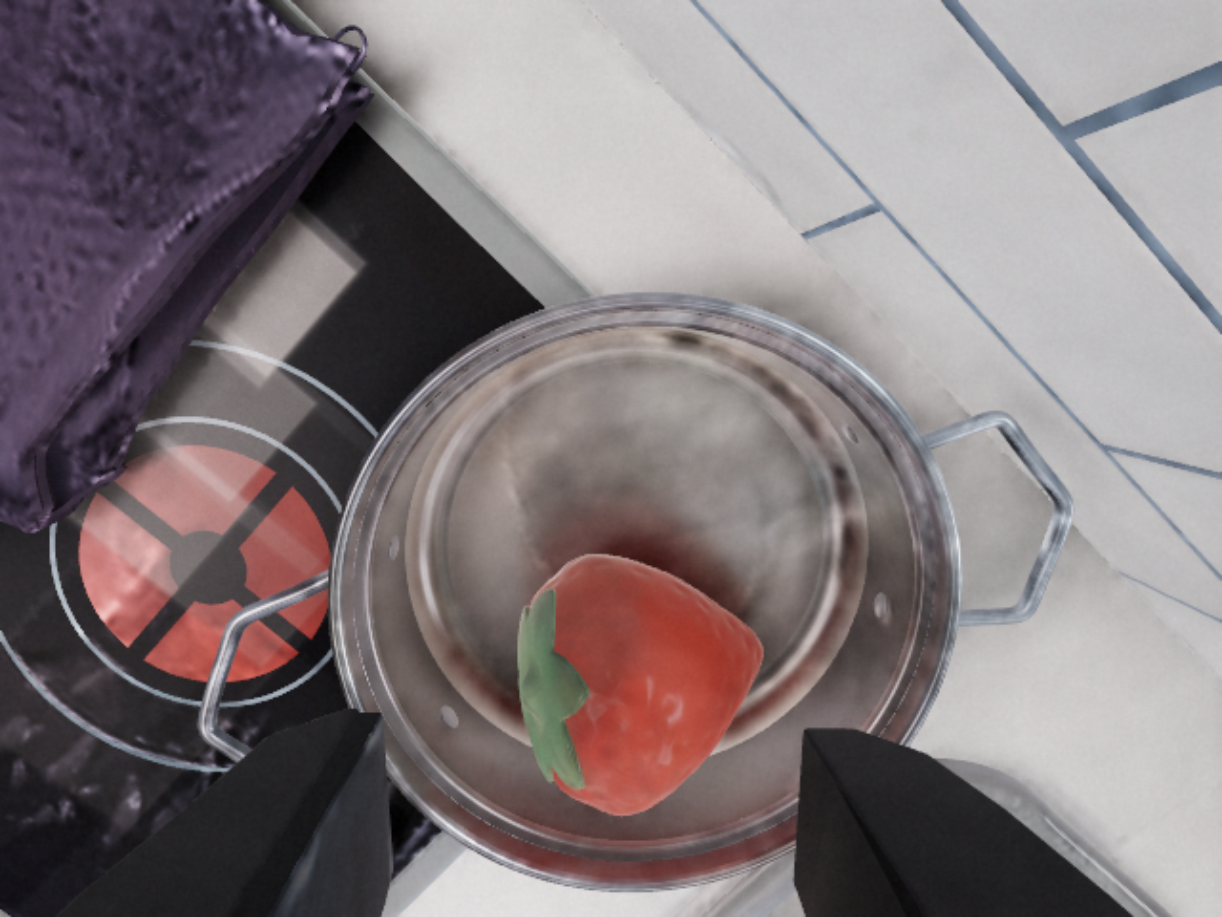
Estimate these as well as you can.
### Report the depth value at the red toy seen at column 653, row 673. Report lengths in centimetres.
10.1

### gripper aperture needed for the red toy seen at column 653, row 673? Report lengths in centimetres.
3.9

